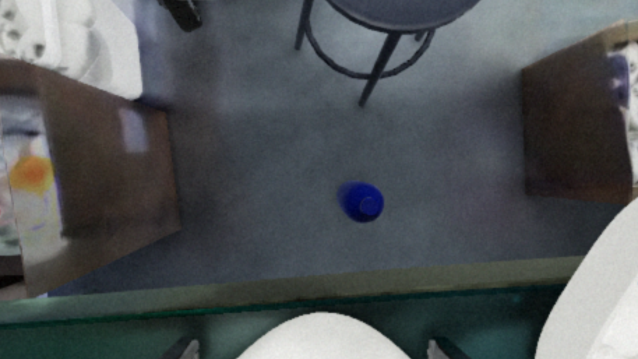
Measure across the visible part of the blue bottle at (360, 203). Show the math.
Actual span ≈ 9.0 cm
Endpoints: (360, 181), (360, 223)
Span in pixels = 223 − 181 = 42 px
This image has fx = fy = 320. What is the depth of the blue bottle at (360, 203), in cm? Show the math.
Distance = focal length × actual span / span in pixels = 320 × 9.0 / 42 = 68.6 cm
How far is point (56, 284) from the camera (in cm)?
44.0
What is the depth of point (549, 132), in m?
0.78
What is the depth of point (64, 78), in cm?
50.5
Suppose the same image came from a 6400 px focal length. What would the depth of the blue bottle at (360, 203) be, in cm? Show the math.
Distance = focal length × actual span / span in pixels = 6400 × 9.0 / 42 = 1371.4 cm
